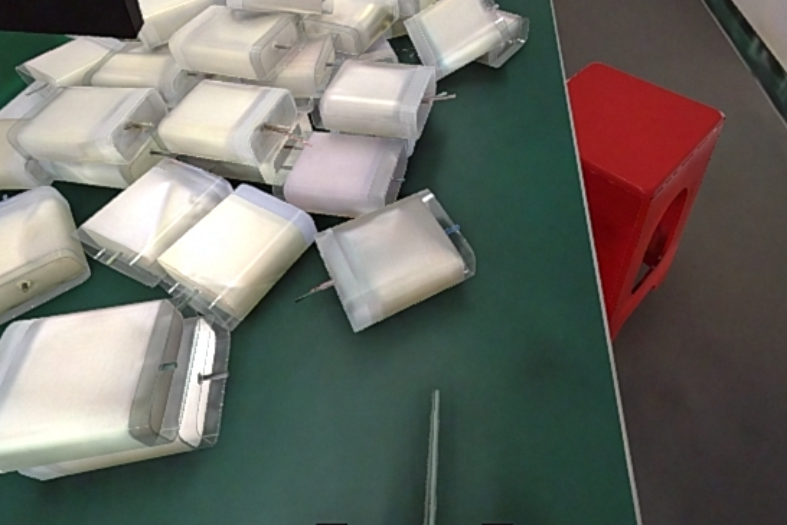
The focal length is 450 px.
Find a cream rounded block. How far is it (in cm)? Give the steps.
Location: (238, 231)
Edges: (201, 220), (272, 285)
Span in the image = √((272 - 201)² + (285 - 220)²) = 96 px
True span ≈ 4.1 cm
Depth = focal length × true span / span in the image = 450 × 4.1 / 96 = 19.2 cm
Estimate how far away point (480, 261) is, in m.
0.19
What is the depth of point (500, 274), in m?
0.18
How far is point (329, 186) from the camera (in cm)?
19.5
